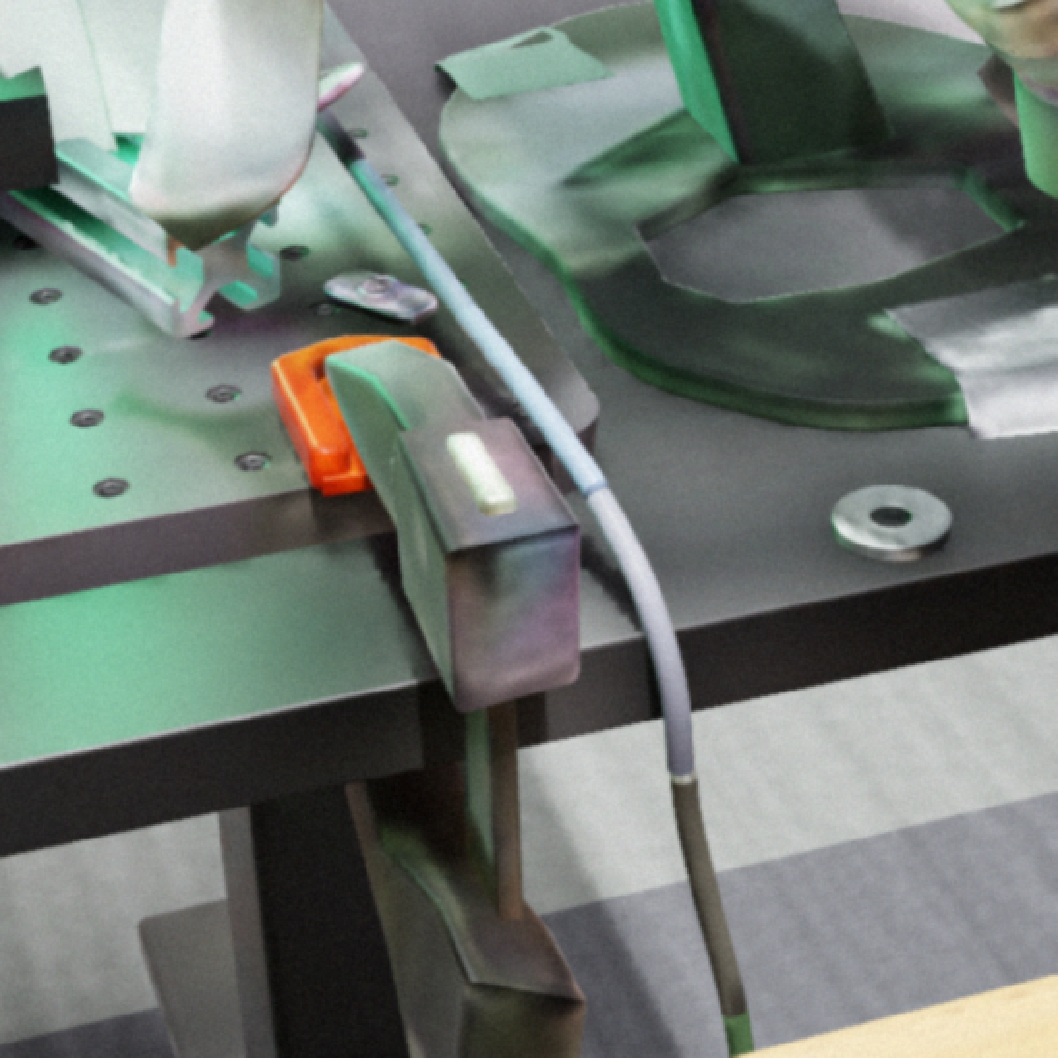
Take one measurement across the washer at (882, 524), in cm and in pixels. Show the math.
True size ≈ 2.0 cm
Edge pixels: (832, 524), (951, 524)
Apparent size = 951 - 832 = 119 px
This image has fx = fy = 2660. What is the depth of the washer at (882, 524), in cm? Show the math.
Distance from the camera = focal length * true size / apparent size = 2660 * 2.0 / 119 = 44.7 cm
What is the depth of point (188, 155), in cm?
47.3
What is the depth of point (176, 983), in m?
1.469
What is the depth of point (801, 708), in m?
1.803
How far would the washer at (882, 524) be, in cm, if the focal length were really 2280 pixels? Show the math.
Distance from the camera = focal length * true size / apparent size = 2280 * 2.0 / 119 = 38.3 cm
